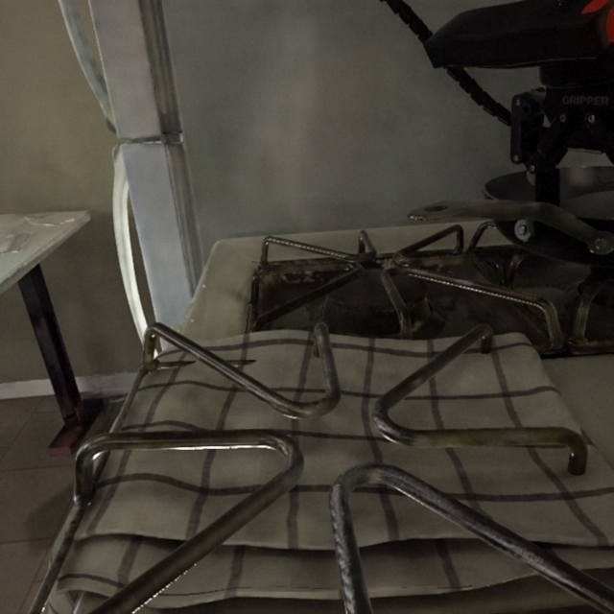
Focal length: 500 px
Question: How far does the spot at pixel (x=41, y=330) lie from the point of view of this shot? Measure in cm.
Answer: About 156.9 centimeters.

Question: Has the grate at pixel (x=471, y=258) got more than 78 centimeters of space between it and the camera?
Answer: No.

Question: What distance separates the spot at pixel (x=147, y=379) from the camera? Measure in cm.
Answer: About 30.1 centimeters.

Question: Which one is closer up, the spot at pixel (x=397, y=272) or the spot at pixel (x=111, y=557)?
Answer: The spot at pixel (x=111, y=557).

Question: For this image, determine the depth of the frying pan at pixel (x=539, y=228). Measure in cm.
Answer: About 36.9 centimeters.

